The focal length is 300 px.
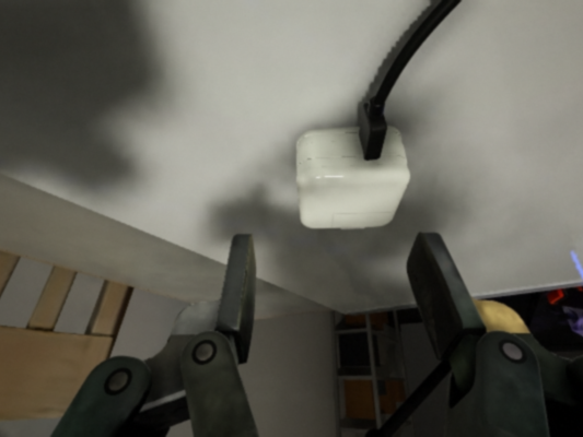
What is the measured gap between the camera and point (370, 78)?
107 millimetres

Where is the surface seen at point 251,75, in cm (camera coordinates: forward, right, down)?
(10.7, -1.4, -5.1)

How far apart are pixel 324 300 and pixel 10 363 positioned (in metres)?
0.36

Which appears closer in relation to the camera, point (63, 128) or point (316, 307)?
point (63, 128)

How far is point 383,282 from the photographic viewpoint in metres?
0.30

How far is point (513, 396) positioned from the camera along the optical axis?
6.4cm

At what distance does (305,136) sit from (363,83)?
0.03 m

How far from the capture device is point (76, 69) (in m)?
0.10

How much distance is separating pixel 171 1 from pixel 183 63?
0.02 metres

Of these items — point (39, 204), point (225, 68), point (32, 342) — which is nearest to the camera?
point (225, 68)

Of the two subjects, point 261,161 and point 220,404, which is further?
point 261,161

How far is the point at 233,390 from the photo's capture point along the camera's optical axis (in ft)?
0.21

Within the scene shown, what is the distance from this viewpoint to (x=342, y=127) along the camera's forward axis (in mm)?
127

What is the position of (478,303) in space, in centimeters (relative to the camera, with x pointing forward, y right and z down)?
(8.7, 5.4, 2.5)

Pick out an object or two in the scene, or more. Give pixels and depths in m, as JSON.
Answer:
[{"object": "white power adapter", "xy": [346, 189], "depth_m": 0.119}, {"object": "black cable", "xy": [405, 52], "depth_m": 0.085}]

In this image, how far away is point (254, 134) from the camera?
0.432ft

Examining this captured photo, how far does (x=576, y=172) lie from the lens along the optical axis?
5.92 inches

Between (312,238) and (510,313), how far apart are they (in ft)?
0.47
